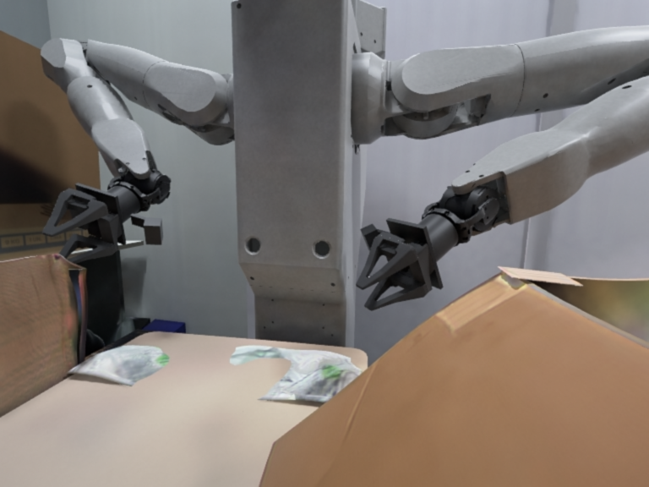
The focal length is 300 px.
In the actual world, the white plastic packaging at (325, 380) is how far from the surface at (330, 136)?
0.35m
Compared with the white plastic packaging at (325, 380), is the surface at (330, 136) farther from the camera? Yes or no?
Yes
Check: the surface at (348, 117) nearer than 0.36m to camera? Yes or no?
No
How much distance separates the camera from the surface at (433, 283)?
0.41m
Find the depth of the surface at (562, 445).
0.10m
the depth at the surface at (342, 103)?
0.44m
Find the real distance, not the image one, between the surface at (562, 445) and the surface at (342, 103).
0.44m
